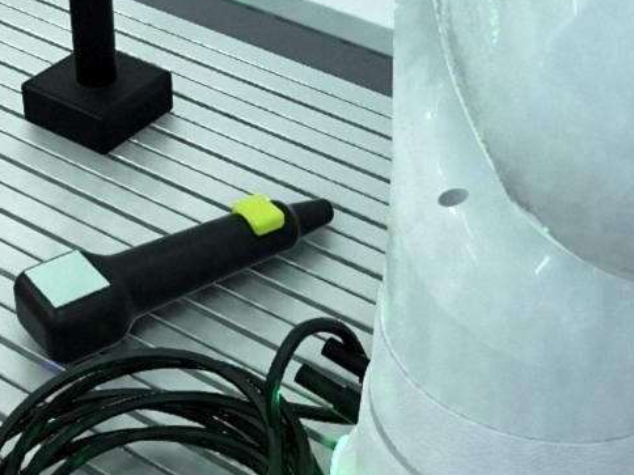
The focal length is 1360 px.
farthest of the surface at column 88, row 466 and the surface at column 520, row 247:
The surface at column 88, row 466.
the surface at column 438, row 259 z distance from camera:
41 cm.
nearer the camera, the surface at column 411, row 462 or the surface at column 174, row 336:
The surface at column 411, row 462.
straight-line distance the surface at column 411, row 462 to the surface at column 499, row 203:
10 cm.
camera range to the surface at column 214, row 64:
93 cm.
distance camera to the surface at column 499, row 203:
41 cm.
